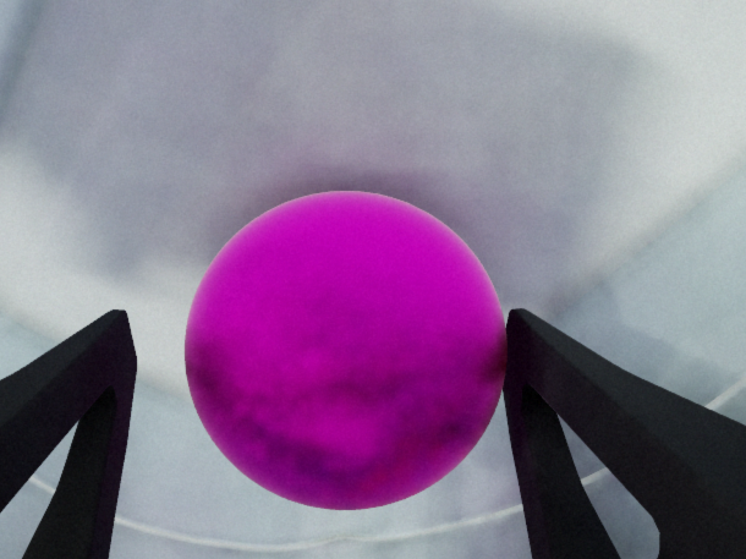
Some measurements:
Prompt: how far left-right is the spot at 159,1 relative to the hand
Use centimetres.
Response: left by 2.7cm

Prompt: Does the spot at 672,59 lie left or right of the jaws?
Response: right

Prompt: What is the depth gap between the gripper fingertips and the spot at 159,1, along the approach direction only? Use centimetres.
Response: 2.0cm

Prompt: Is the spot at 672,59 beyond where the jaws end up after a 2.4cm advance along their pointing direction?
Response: no

